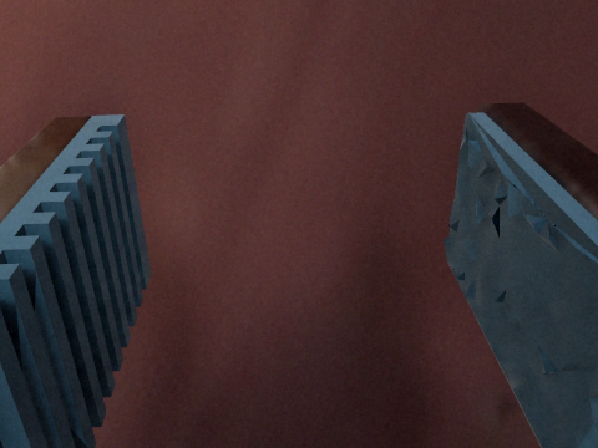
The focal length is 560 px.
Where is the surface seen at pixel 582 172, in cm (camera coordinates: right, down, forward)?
(2.7, -0.5, 5.3)

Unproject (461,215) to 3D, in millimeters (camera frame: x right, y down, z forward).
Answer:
(21, -1, 74)

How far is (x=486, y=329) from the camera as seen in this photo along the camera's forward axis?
0.066 metres

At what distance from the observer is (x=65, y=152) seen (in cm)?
5.9

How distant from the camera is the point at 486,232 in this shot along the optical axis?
6.6 cm

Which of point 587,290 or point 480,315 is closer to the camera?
point 587,290

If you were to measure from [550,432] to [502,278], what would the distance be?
1.6 centimetres

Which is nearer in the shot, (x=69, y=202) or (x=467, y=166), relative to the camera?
(x=69, y=202)

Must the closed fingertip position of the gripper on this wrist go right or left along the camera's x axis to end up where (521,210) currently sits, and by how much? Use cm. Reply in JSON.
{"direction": "right", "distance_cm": 2.3}

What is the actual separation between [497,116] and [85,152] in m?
0.048

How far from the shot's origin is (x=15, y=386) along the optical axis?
0.039 m

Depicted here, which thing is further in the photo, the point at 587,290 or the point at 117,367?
the point at 117,367

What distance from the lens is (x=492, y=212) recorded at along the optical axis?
63 millimetres

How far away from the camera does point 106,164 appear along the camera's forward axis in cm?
6.2

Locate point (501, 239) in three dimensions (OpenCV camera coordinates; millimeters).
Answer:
(22, 2, 61)

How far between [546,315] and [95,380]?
0.143 ft

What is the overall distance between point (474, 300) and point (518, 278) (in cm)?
1.5

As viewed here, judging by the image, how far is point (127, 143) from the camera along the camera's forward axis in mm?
71

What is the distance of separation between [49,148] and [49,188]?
0.037 ft

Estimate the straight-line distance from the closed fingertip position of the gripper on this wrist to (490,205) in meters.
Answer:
0.026

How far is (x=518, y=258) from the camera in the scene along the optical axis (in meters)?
0.057

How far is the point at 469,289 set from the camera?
0.071 metres

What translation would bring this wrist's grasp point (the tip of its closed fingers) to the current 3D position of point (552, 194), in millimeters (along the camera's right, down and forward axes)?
(24, 1, -26)
